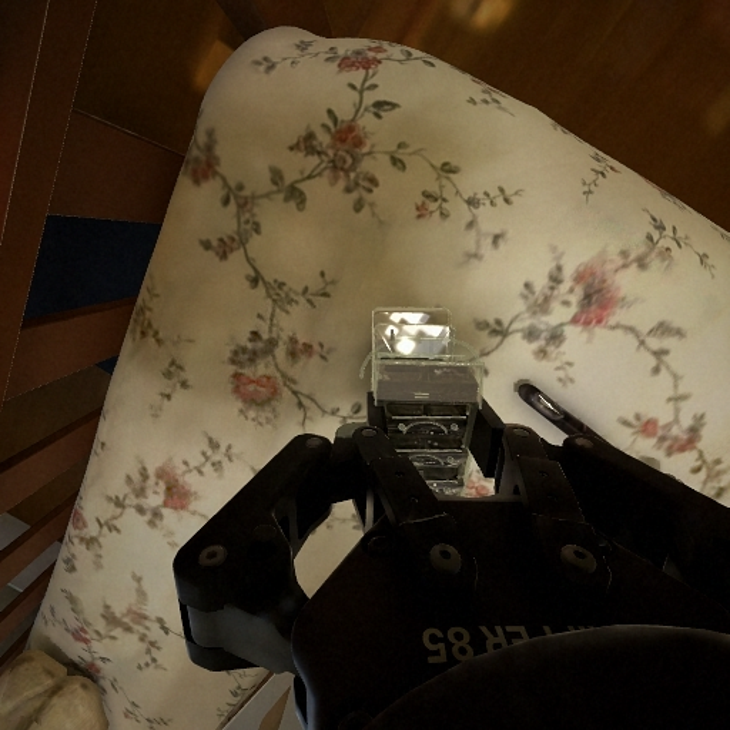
the black razor at x=551, y=405 depth from viewpoint - 0.23 metres
line length the black razor at x=551, y=405 to the spot at pixel x=22, y=284 - 0.30 metres
viewer distance to the spot at pixel x=22, y=284 - 0.18 metres
camera-to-spot at pixel x=689, y=417 distance - 0.24 metres
dist the spot at pixel x=62, y=14 to the spot at pixel x=435, y=414 - 0.21 metres
foreground pick, the spot at pixel x=89, y=725 vs the spot at pixel x=62, y=14 - the spot at pixel x=62, y=14
the spot at pixel x=435, y=414-the spot at pixel x=141, y=368 closer to camera - the spot at pixel x=435, y=414
